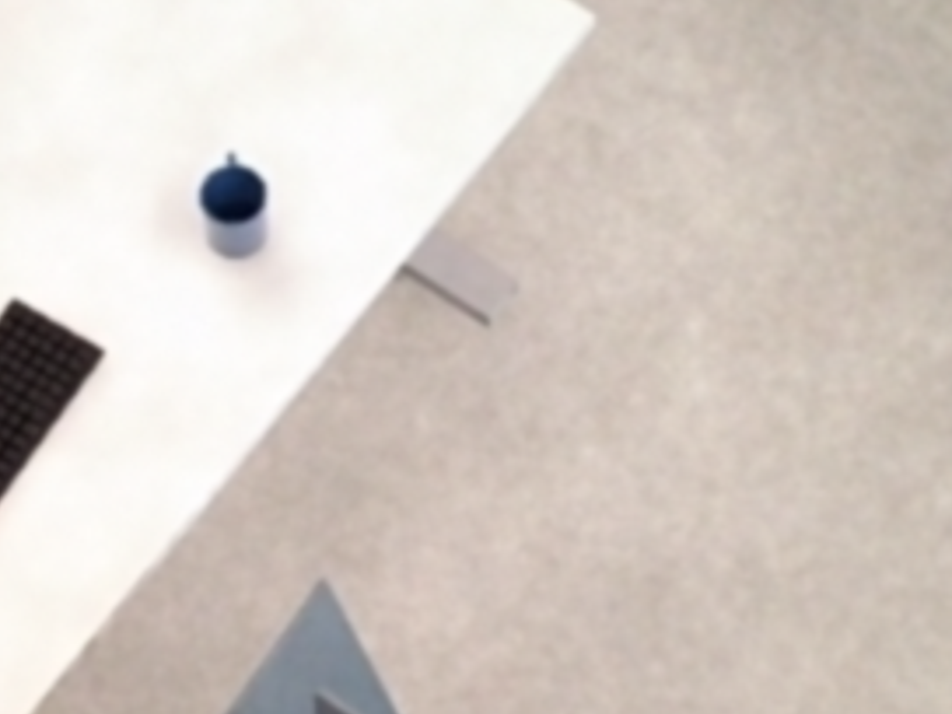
Edge to edge, how wide is the desk mug @ (222, 194), in cm? Roughly is fine. Tell me briefly.
=> To grasp the desk mug @ (222, 194), the gripper must open about 8 centimeters.
How long is the desk mug @ (222, 194) in actual size, in cm? Roughly is fine. Tell me briefly.
=> A ruler laid along the desk mug @ (222, 194) would read about 12 centimeters.
What distance is the desk mug @ (222, 194) from the camera at, in cm? Roughly is fine. Tell me briefly.
=> The desk mug @ (222, 194) is at a depth of 487 centimeters.
